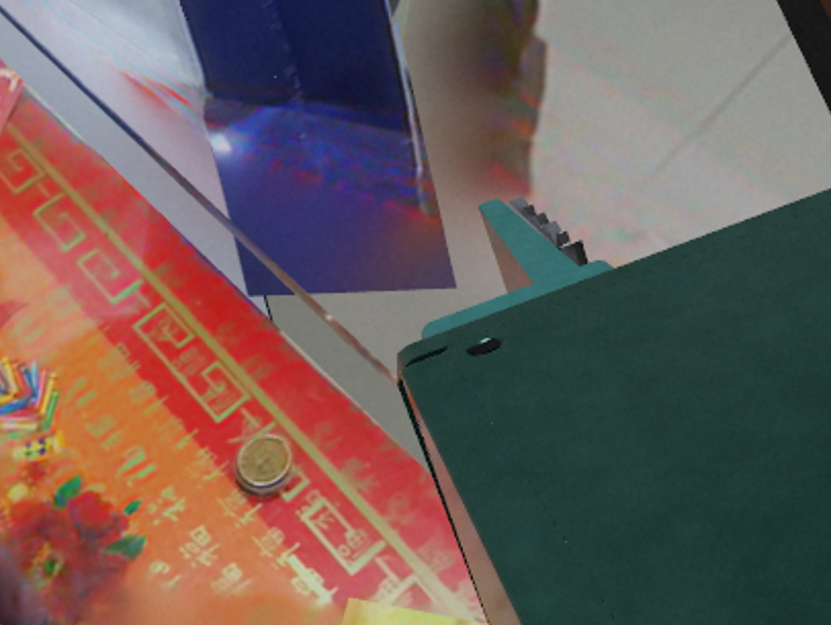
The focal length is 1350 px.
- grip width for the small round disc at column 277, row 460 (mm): 24
